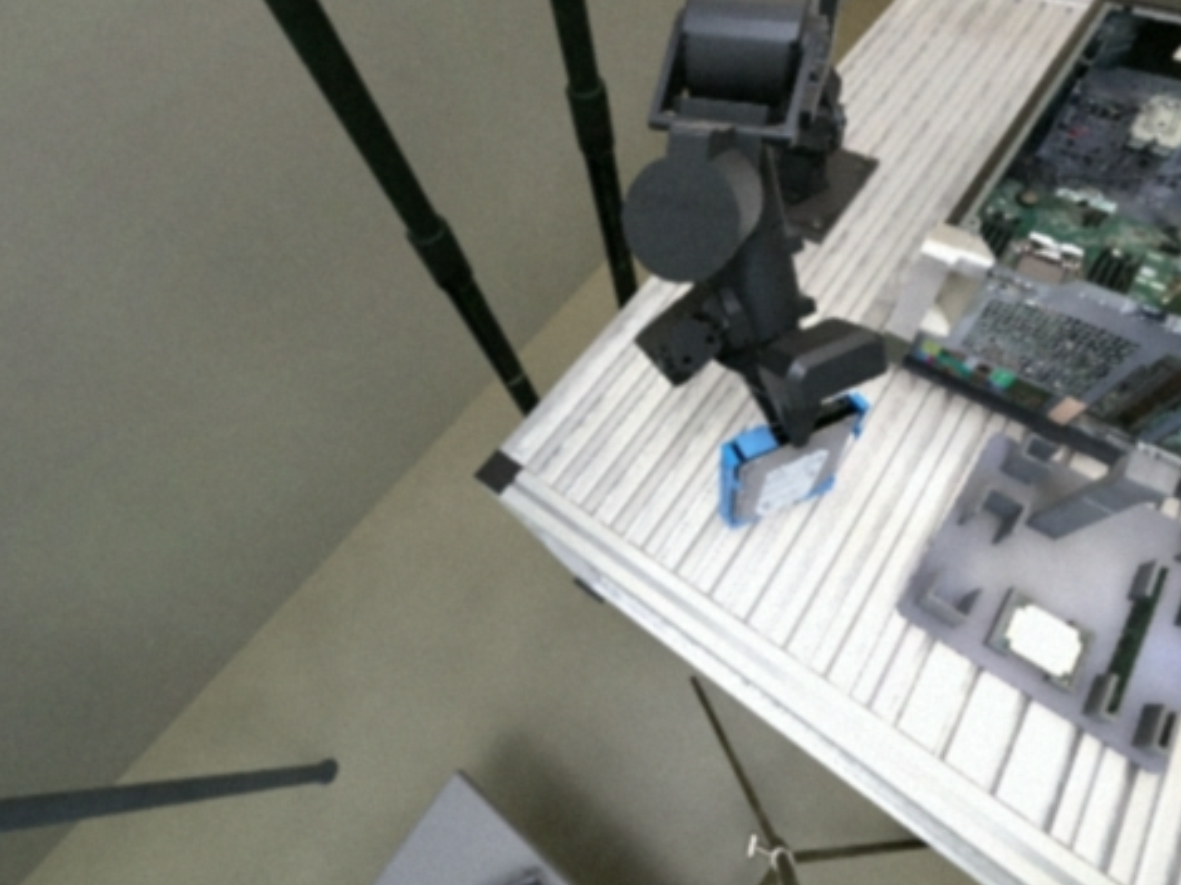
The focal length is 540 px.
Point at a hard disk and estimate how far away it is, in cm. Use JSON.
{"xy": [770, 466], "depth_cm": 40.8}
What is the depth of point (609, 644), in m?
1.121
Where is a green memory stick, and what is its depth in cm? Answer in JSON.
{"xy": [1132, 649], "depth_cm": 43.3}
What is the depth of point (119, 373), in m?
0.762
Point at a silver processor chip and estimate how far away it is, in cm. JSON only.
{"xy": [1026, 632], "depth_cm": 45.3}
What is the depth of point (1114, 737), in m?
0.425
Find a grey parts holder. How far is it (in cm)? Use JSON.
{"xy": [1069, 569], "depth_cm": 48.5}
